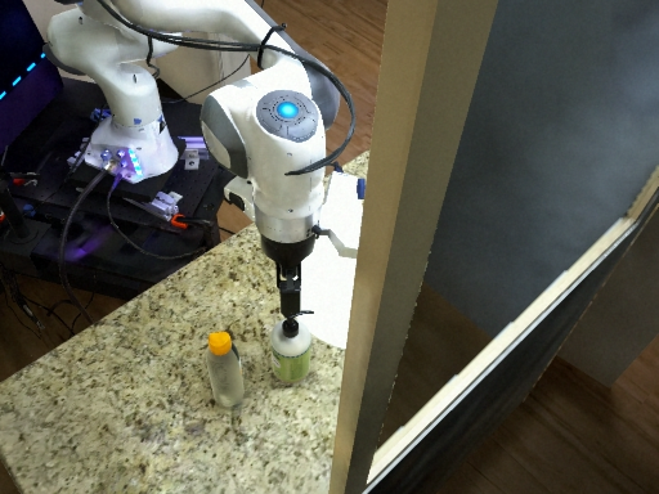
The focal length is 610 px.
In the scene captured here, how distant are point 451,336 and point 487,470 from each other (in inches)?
51.61

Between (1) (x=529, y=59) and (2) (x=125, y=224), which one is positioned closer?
(1) (x=529, y=59)

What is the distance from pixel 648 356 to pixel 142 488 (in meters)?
1.796

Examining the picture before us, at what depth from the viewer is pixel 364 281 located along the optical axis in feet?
1.382

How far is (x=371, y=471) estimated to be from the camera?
0.862 meters

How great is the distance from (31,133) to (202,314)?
0.838 meters

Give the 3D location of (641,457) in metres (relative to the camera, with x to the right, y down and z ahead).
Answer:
(0.961, 0.648, 1.875)

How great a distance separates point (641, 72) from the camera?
576 mm

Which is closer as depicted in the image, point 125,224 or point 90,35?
point 90,35

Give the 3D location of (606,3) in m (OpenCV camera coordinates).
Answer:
(0.184, -0.162, 0.405)

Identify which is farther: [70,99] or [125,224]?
[70,99]

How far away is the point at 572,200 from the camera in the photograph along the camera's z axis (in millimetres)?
706

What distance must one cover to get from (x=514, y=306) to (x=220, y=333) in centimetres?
43.2

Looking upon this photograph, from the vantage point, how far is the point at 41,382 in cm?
105.9

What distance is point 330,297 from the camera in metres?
1.339

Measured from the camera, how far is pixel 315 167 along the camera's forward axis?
26.15 inches

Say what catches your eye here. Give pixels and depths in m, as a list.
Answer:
- spray container (229, 396): 1.014 m
- soap pump bottle (285, 351): 0.987 m

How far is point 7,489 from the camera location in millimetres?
1744
